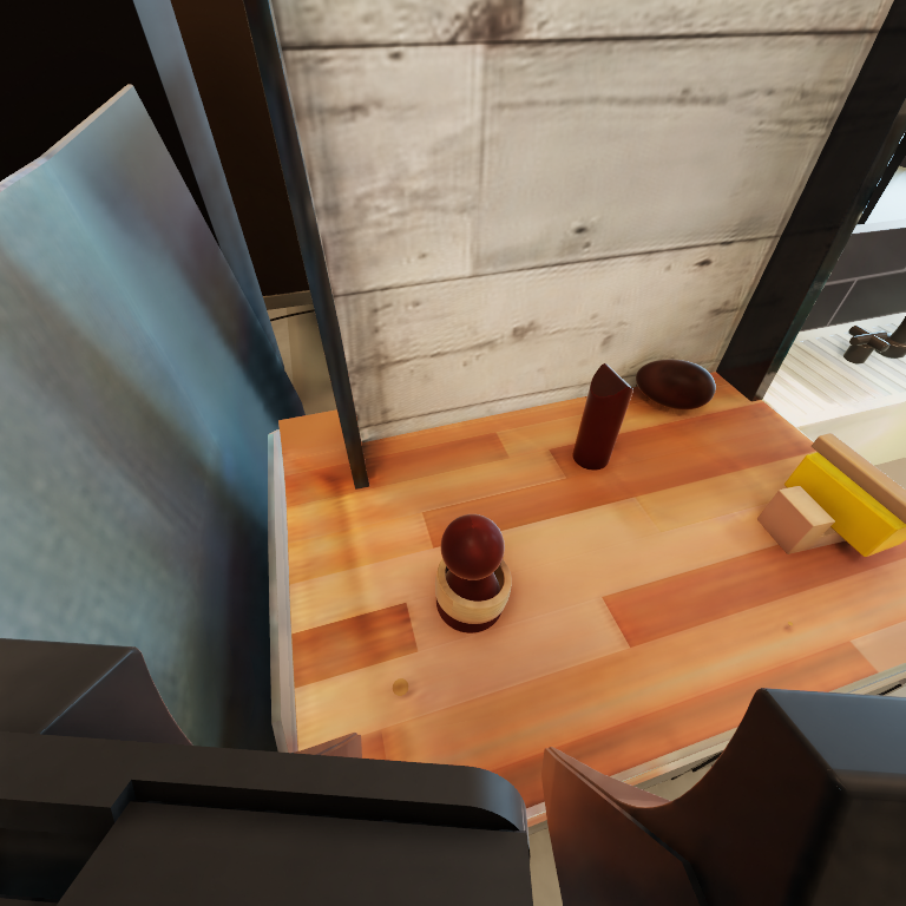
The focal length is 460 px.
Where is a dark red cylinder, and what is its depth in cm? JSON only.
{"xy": [610, 387], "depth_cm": 29.1}
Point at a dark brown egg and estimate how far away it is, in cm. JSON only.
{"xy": [651, 378], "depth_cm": 37.0}
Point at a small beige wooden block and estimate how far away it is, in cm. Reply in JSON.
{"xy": [790, 512], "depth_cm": 27.9}
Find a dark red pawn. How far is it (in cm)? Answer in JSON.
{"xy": [467, 533], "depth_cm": 21.3}
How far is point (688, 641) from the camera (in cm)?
24.9
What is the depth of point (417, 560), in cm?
28.4
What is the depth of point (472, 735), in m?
0.22
